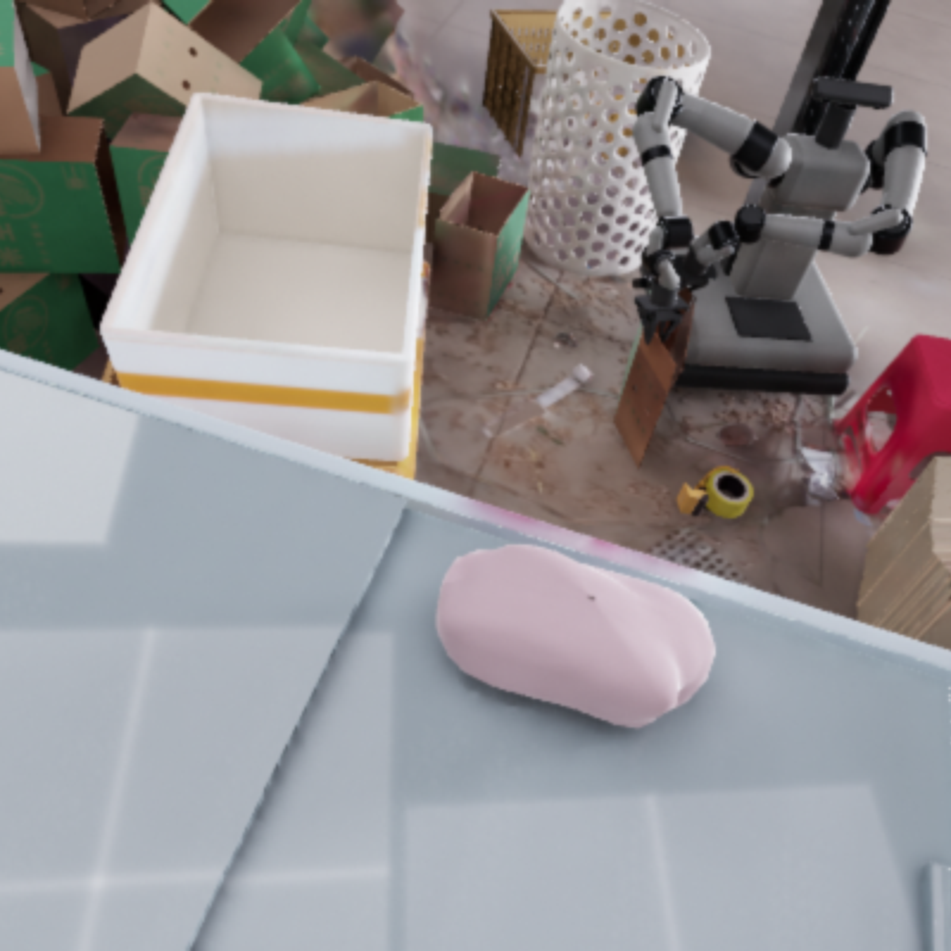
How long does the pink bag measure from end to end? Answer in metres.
~0.26 meters.

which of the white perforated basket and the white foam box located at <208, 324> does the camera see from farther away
The white perforated basket.

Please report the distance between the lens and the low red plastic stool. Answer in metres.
~1.87 meters.

